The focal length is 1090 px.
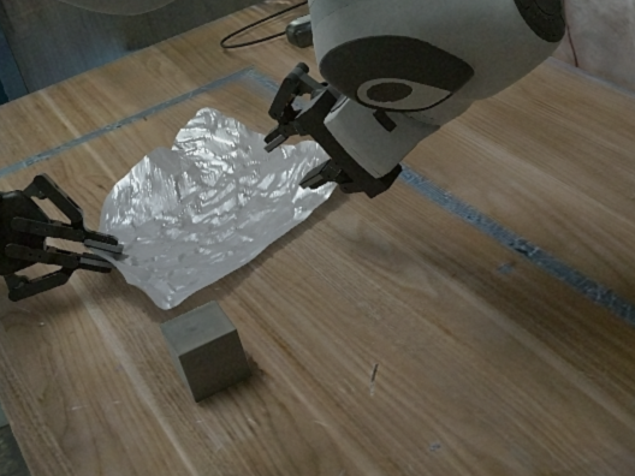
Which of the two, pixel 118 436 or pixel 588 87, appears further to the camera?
pixel 588 87

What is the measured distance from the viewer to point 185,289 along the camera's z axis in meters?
1.035

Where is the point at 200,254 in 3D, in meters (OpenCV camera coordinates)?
(-0.118, 0.016, 1.102)

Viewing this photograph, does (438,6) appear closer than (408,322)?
Yes

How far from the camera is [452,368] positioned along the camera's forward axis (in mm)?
887

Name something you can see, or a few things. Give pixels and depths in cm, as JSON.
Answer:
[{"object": "grey block", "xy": [207, 329], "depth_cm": 91.6}]

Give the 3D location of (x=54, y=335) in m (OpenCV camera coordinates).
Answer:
(-0.252, 0.094, 1.055)

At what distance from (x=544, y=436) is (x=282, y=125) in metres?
0.369

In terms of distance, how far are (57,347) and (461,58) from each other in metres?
0.499

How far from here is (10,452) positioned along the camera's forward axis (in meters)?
2.251

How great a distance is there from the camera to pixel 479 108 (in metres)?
1.242

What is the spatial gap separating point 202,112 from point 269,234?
247 mm

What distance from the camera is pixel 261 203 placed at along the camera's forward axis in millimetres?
1152

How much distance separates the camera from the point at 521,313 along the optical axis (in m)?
0.925

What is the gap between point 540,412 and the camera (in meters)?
0.824

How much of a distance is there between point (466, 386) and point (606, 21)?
0.527 meters

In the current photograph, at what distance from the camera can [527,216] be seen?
1.042 metres

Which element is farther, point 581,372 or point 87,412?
point 87,412
